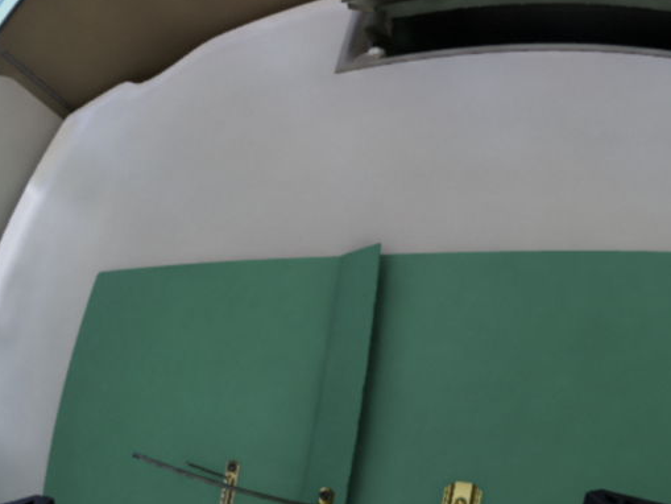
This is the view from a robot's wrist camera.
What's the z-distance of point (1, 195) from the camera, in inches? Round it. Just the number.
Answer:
22
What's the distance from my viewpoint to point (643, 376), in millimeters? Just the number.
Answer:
138
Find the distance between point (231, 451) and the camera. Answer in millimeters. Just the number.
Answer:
198
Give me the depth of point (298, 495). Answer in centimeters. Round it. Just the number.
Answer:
17
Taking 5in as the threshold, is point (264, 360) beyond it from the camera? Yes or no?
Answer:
yes
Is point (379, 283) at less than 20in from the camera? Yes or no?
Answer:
yes
